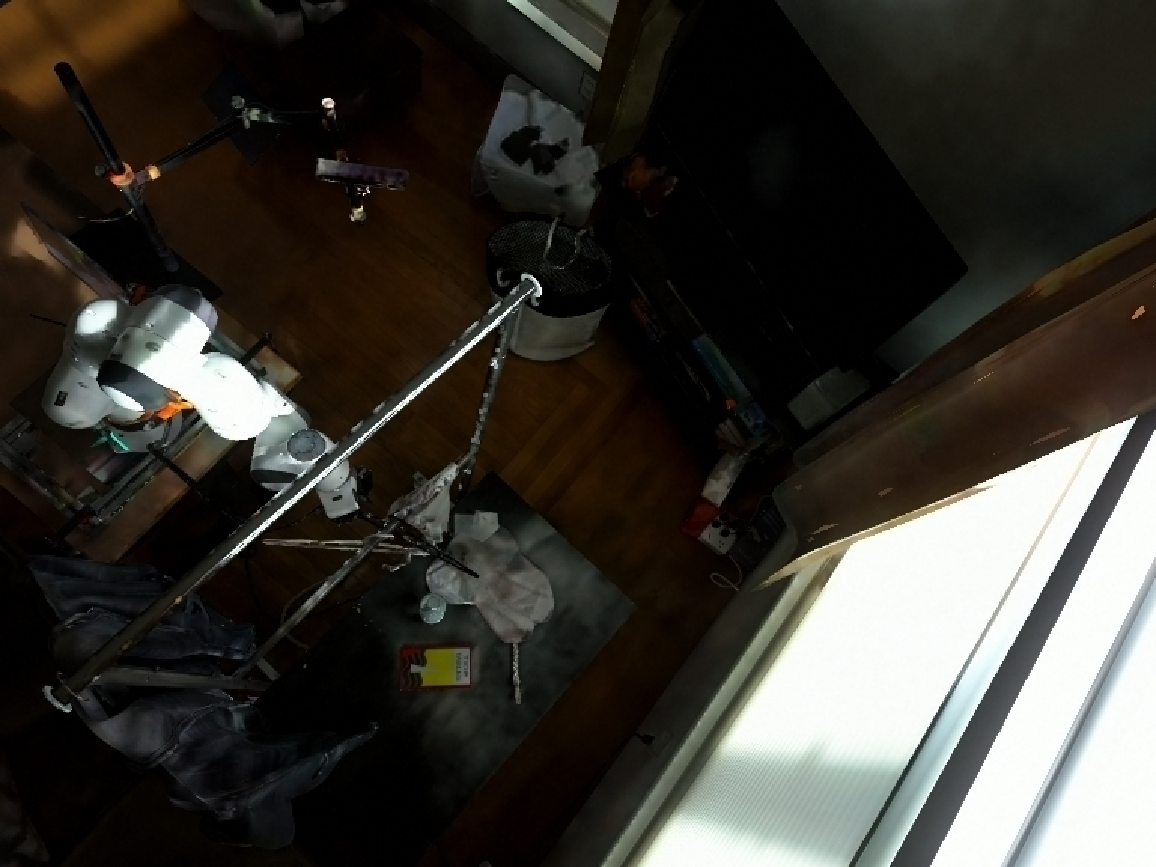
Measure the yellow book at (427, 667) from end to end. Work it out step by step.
Real size: about 17.7 cm
Opposite edges: (400, 668), (470, 666)
Size in pixels = sqrt((470 - 400)^2 + (668 - 666)^2) = 70 px
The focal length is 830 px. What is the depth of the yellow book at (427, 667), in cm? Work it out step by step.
Distance from the camera = focal length * real size / size in pixels = 830 * 17.7 / 70 = 209.9 cm
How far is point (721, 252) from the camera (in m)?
2.56
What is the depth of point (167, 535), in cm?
254.7
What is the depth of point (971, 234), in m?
2.40
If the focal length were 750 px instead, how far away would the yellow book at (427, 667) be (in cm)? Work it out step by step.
Distance from the camera = focal length * real size / size in pixels = 750 * 17.7 / 70 = 189.6 cm
